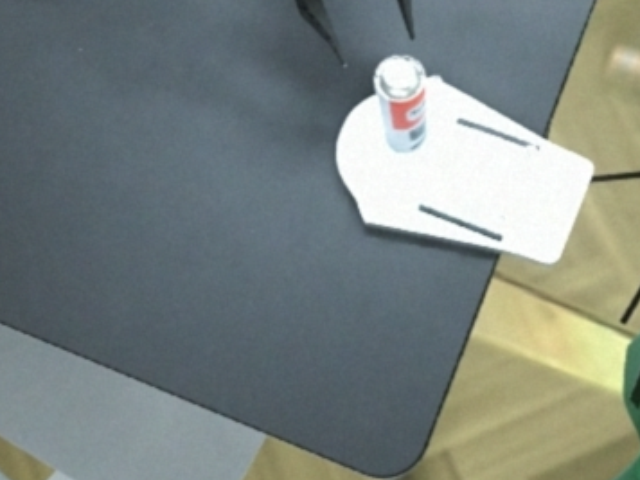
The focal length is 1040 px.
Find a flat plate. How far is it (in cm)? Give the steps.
Position in the image: (502, 182)
Endpoints: (343, 127), (573, 218)
Apparent size = √((573 − 343)² + (218 − 127)²) = 247 px
True size ≈ 27.5 cm
Depth = focal length × true size ÷ apparent size = 1040 × 27.5 ÷ 247 = 115.8 cm
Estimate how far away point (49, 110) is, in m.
1.25
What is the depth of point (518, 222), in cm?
112.7
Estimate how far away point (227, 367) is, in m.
1.13
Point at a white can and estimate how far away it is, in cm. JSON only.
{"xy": [407, 105], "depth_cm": 103.6}
